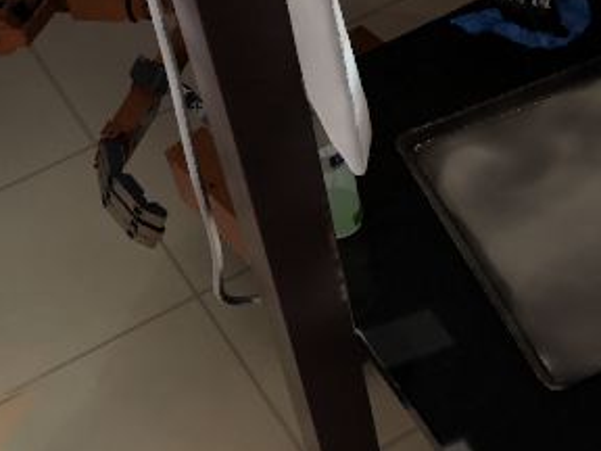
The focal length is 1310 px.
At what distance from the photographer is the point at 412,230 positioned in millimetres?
2108

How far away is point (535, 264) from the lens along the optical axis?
6.642 feet

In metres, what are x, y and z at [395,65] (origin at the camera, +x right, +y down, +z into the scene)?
(0.171, -0.285, 2.357)

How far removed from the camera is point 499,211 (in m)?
2.10

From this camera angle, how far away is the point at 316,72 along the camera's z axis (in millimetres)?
1482

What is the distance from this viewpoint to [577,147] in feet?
7.11

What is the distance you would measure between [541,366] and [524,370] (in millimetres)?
26

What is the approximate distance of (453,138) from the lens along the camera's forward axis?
222.0 cm

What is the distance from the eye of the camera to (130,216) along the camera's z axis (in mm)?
2052

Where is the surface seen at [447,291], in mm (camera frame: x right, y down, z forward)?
(228, 102, 2019)

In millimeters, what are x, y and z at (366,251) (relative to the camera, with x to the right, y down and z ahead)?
(105, 42, 2095)

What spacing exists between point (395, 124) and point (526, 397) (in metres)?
0.60

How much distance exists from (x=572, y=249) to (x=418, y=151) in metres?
0.33

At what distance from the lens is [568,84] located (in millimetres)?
2253

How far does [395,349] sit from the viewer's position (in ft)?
6.44
